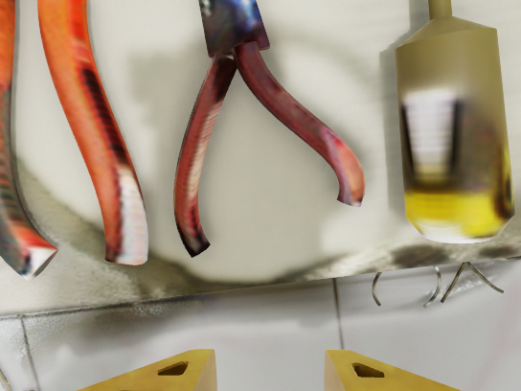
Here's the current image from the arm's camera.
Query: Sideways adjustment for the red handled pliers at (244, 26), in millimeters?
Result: The lateral shift required before the jaws line up with the red handled pliers at (244, 26) is 10 millimetres left.
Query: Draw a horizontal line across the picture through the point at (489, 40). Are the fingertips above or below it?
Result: In the picture, the fingertips are below the point at (489, 40).
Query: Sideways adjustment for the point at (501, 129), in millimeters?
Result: The lateral shift required before the jaws line up with the point at (501, 129) is 84 millimetres right.
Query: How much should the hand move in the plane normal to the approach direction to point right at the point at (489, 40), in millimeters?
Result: To line the gripper up with the point at (489, 40) in its own frame, it should move 77 millimetres right and 69 millimetres up.
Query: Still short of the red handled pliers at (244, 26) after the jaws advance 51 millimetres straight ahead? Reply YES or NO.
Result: YES.
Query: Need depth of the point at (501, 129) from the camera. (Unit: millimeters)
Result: The estimated depth of the point at (501, 129) from the camera is 145 millimetres.
